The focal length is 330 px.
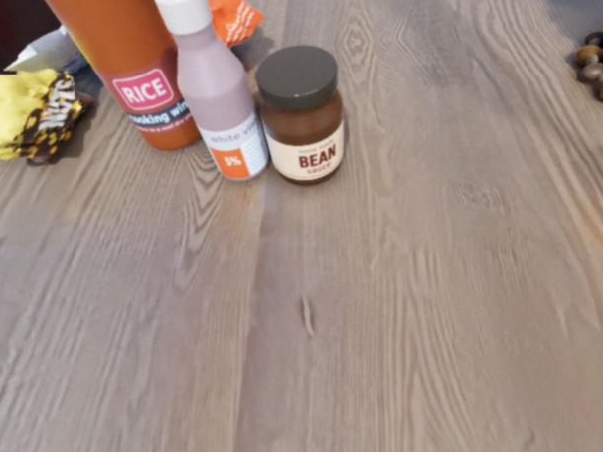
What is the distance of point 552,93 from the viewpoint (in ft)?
0.98

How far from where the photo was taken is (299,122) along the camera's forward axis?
217 mm

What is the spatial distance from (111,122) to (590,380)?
443 mm

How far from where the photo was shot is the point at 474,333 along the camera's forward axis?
20.4cm

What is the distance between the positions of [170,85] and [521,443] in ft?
1.08

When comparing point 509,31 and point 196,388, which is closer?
point 196,388

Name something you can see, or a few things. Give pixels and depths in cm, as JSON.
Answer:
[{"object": "yellow snack bag", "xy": [38, 125], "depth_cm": 28.5}, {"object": "dark sauce jar", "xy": [314, 130], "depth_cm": 22.1}]

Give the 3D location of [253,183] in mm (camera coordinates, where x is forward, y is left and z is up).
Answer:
(283, 41, 37)

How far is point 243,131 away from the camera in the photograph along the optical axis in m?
0.24

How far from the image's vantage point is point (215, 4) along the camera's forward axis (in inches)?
11.76

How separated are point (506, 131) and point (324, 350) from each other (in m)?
0.24

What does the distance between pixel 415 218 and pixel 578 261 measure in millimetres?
107

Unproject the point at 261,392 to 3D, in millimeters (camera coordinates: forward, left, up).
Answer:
(199, 24, -102)

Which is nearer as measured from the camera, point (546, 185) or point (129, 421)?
point (129, 421)

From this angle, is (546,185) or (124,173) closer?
(546,185)

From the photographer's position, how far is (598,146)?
264 mm

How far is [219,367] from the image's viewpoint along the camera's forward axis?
0.21 metres

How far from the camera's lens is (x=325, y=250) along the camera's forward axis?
24.3cm
